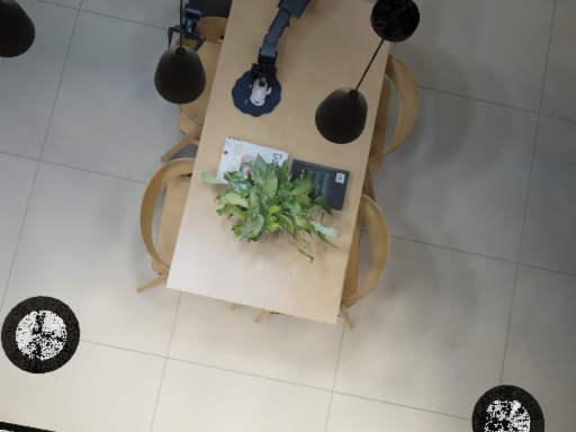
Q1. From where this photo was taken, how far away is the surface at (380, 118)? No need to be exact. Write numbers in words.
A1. Fifteen feet.

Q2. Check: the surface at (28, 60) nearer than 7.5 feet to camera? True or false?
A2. False.

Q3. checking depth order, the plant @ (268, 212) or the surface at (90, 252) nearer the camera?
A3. The plant @ (268, 212).

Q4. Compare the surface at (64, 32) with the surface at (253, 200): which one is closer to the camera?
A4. The surface at (253, 200).

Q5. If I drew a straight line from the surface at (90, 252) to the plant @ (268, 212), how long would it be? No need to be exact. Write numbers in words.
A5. Four feet.

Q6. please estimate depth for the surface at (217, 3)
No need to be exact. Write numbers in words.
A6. Sixteen feet.

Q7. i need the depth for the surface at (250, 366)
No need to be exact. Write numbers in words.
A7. Fifteen feet.

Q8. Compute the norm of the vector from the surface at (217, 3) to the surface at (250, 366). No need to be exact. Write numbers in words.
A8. Six feet.

